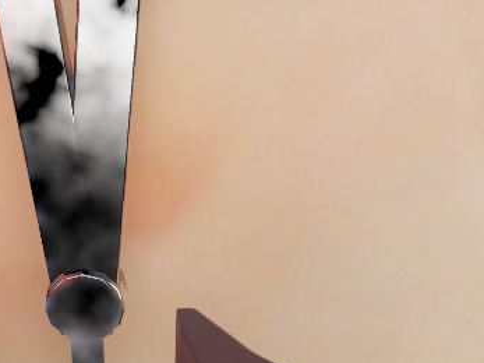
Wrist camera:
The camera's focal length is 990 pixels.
Query: what is distance of the spot at (60, 250) to the camera
Reply in plain English.
Result: The range from the camera to the spot at (60, 250) is 0.141 metres.
Query: what is distance of the spot at (21, 36) to the camera
Reply in plain English.
Result: The range from the camera to the spot at (21, 36) is 0.127 metres.
Query: what is distance of the spot at (92, 204) to the camera
Reply in plain English.
Result: The range from the camera to the spot at (92, 204) is 0.137 metres.
Query: How far do the fingertips need to slide left or right to match up with the spot at (60, 250)? Reply in plain English.
Result: Taken left-right from the claw, the spot at (60, 250) is located 0.003 metres to the left.
Query: You're looking through the wrist camera. How would you move to aim straight at the spot at (92, 204)? Reply in plain English.
Result: To face the spot at (92, 204) head-on, the hand should translate 0.002 metres to the right and 0.022 metres up.
Query: From the jaws, how far left or right is the spot at (21, 36)? Reply in plain English.
Result: The left/right gap between the gripper fingers and the spot at (21, 36) measures 0.007 metres to the left.
Query: Along the gripper's own up/down axis, how far is the spot at (21, 36) from the gripper's pointing line? Reply in plain English.
Result: Relative to where the jaws point in the wrist view, the spot at (21, 36) is 0.045 metres up.
Query: How much higher or lower than the tool line is the spot at (60, 250), as seen by the wrist camera? Reply in plain English.
Result: On the wrist cam picture, the spot at (60, 250) is away from where the fingers aim, vertically, by 0.014 metres up.
